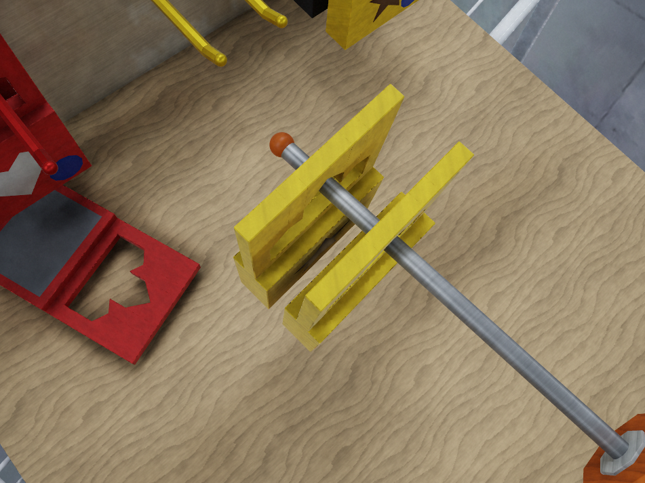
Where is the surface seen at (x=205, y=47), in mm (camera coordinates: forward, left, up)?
(231, 48, 80)

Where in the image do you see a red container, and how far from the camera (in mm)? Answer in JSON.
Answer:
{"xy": [47, 240], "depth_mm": 312}

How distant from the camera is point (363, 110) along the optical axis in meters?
0.16

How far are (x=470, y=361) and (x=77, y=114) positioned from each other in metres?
0.29

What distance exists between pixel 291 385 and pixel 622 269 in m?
0.22

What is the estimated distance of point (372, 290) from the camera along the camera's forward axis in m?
0.33

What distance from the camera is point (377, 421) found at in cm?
30.7

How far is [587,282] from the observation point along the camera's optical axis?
342mm

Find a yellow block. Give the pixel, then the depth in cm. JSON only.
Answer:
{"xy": [366, 259], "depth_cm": 15.1}

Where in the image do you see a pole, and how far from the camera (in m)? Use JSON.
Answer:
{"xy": [643, 436], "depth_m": 0.150}

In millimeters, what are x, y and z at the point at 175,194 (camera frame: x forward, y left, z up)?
(346, 91, 29)

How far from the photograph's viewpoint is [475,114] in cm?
37.9

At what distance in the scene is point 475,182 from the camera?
361 mm

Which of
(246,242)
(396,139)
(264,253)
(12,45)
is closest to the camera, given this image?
(246,242)

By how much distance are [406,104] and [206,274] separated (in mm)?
175

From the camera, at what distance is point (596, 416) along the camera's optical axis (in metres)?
0.15

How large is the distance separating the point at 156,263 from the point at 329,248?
0.372 feet

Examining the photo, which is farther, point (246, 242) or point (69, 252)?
point (69, 252)

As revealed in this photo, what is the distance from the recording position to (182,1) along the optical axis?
34.7cm
